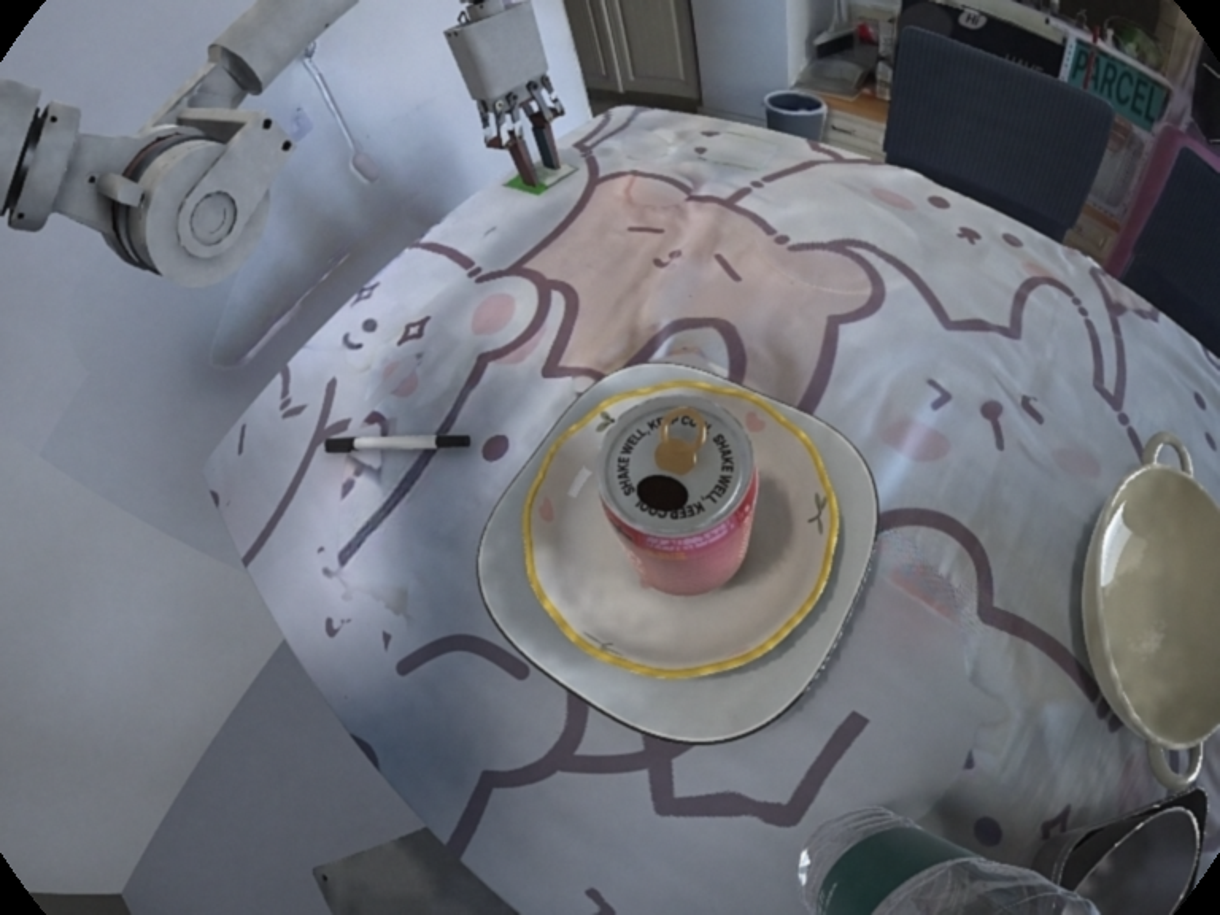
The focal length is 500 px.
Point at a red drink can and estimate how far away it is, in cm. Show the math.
Position in the image: (704, 467)
Edges: (599, 494), (755, 494)
Span in the image = 755 − 599 = 156 px
Physical span ≈ 5.8 cm
Distance = focal length × physical span / span in the image = 500 × 5.8 / 156 = 18.6 cm
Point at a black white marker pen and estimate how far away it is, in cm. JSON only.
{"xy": [386, 442], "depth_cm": 34.8}
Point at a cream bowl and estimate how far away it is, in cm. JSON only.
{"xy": [1166, 544], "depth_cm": 18.2}
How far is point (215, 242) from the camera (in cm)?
15.9
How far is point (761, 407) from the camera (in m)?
0.246
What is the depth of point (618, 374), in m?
0.293
